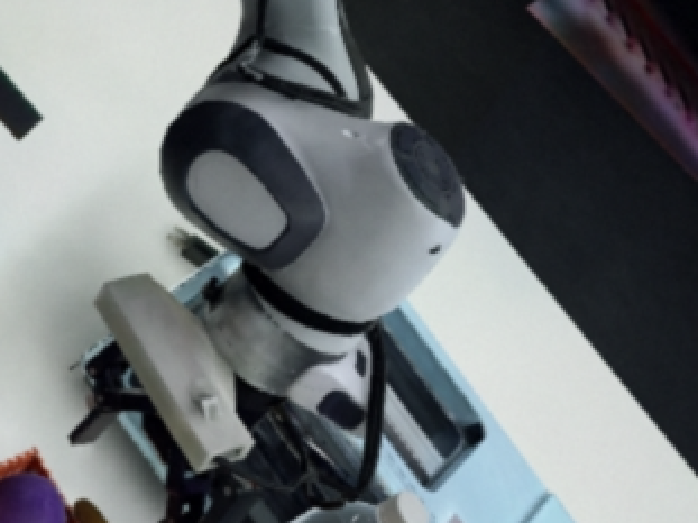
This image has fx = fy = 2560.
Measured in 3D, the distance from the surface at (481, 328) to the surface at (398, 411) is fifty-three centimetres.
Measured in 3D, the distance from the surface at (126, 313) to the surface at (52, 115) is seventy centimetres.
Measured in 3D, the distance from the surface at (236, 7) to the surface at (355, 142) is one hundred four centimetres.
The z-distance from the camera to the surface at (481, 328) is two hundred fifty-six centimetres.
The surface at (355, 142) sits one hundred fifty-two centimetres from the camera.
Ranking the surface at (236, 7) and the surface at (126, 313) by depth, the farther comes out as the surface at (236, 7).
